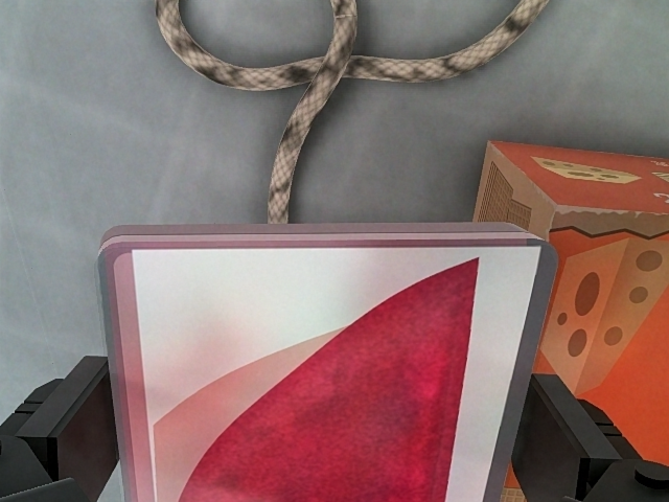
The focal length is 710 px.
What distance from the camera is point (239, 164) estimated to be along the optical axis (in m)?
0.20

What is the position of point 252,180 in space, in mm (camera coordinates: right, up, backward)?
(-24, 21, -207)

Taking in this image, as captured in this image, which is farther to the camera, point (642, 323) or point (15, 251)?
point (15, 251)

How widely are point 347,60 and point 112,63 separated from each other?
6.5 centimetres

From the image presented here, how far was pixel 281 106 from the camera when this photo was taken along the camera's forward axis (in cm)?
19.7

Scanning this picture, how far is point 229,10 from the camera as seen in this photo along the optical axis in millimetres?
187

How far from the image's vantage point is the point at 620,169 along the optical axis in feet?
0.61

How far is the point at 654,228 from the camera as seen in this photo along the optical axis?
157 millimetres

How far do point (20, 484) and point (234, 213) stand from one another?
0.410ft

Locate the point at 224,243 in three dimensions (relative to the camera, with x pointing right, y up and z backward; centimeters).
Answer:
(-1.9, 0.1, -12.3)

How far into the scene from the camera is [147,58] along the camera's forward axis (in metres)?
0.19

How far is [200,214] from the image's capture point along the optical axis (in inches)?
8.31

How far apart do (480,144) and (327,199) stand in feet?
0.15

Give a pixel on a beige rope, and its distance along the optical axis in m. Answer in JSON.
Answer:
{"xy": [325, 68], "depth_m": 0.178}

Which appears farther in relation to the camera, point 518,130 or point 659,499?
point 518,130

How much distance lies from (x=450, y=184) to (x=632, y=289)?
63 mm

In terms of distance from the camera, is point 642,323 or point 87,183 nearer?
point 642,323

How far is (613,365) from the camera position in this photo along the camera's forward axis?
0.17 meters
